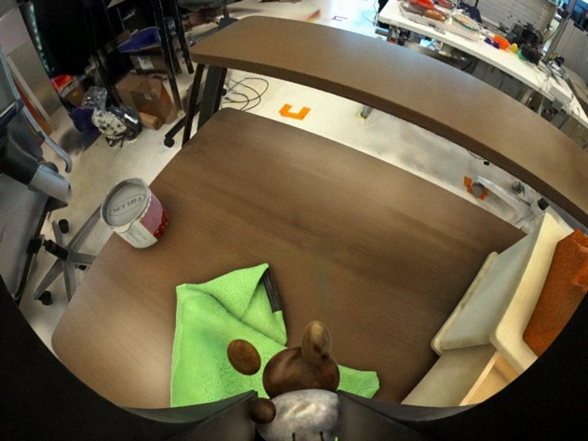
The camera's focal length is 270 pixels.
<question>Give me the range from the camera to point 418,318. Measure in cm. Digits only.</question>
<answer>24.7</answer>
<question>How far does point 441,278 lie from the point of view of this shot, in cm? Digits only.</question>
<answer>26.6</answer>
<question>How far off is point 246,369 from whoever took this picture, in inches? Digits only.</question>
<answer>3.4</answer>
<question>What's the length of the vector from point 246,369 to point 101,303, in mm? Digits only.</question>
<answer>271</answer>
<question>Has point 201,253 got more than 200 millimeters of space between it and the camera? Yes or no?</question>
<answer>Yes</answer>
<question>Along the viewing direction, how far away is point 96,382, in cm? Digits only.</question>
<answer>20.5</answer>
